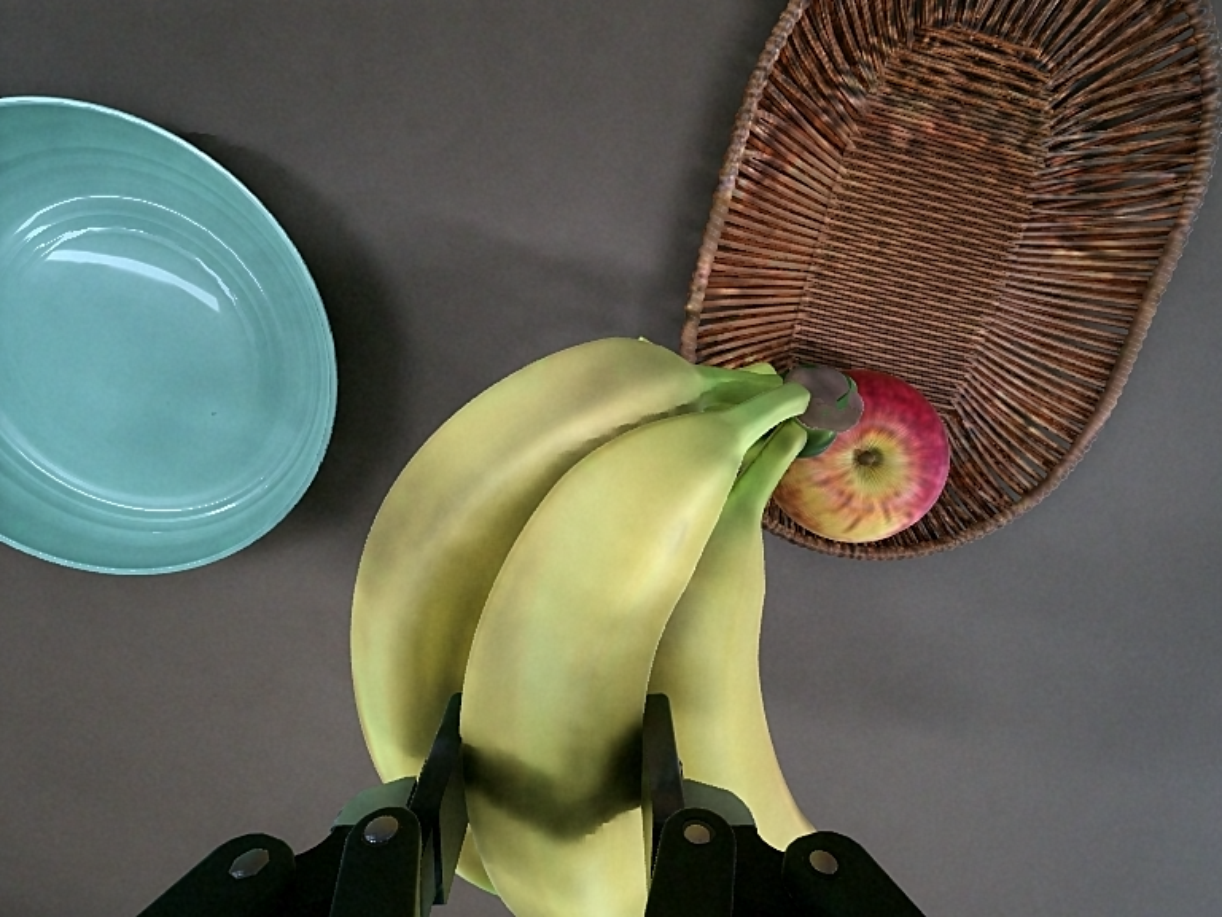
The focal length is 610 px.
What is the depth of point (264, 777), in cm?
35.2
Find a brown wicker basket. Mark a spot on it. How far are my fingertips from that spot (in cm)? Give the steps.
Where the fingertips would meet: at (556, 723), depth ≈ 14.7 cm
Brown wicker basket: at (852, 298), depth ≈ 29.1 cm
Forward = object depth − fingertip depth = 29.1 − 14.7 = 14.4 cm
Right of the fingertips ≈ 12.8 cm
Down from the fingertips ≈ -14.0 cm
Distance = √(forward² + right² + down²) = √(14.4² + 12.8² + (-14.0)²) = 23.8 cm
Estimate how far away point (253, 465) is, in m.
0.298
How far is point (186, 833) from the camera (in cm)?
35.9
